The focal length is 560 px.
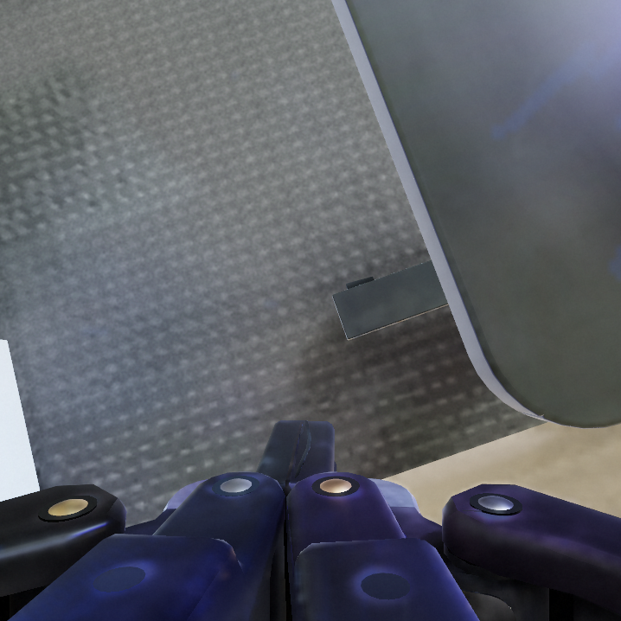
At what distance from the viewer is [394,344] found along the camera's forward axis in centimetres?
83.5

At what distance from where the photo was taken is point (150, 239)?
0.878 meters

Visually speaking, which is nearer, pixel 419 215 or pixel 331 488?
pixel 331 488

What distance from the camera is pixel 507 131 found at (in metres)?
0.114

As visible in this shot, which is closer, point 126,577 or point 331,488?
point 126,577

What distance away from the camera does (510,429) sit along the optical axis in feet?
2.658

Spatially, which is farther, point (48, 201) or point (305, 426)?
point (48, 201)

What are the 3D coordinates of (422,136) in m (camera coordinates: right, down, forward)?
(0.024, -0.037, 0.115)

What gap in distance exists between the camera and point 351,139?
2.874ft

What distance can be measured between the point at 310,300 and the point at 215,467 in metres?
0.280

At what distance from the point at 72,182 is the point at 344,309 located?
19.42 inches

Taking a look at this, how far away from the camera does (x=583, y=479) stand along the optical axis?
0.160 meters

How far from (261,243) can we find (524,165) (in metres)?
0.766

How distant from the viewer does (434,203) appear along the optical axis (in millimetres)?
113

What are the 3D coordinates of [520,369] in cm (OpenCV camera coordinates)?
(4.1, 1.1, 10.9)

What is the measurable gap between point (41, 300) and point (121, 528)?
90.5cm

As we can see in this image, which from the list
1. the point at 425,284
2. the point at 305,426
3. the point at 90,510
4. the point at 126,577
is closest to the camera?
the point at 126,577

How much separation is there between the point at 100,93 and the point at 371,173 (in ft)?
1.534

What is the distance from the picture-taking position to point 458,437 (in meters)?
0.814

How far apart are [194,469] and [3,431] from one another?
0.264 metres

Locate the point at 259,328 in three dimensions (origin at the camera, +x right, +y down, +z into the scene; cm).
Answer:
(-7.6, 2.5, 85.1)

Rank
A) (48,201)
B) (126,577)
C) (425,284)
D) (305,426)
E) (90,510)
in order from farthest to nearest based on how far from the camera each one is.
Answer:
(48,201) → (425,284) → (305,426) → (90,510) → (126,577)

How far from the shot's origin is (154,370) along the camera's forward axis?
0.854 m
